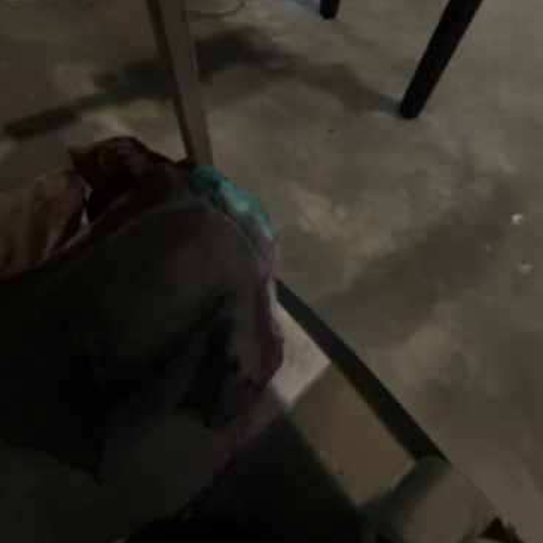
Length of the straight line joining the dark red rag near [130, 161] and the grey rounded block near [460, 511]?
The distance of the dark red rag near [130, 161] from the grey rounded block near [460, 511] is about 65.9 cm.
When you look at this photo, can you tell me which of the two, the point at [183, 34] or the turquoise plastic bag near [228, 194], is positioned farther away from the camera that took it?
Between the turquoise plastic bag near [228, 194] and the point at [183, 34], the one that lies farther from the camera is the point at [183, 34].
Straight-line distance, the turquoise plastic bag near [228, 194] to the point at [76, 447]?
Measured point to point, the turquoise plastic bag near [228, 194] and the point at [76, 447] are 38.3 cm apart.
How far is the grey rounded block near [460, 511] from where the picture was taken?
The camera's distance to the grey rounded block near [460, 511] comes out to 33.3 cm.
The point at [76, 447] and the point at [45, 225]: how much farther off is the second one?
Relative to the point at [76, 447], the point at [45, 225] is further back by 17.5 cm.
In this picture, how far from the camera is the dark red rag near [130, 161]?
The dark red rag near [130, 161] lies at roughly 43.1 cm from the camera.
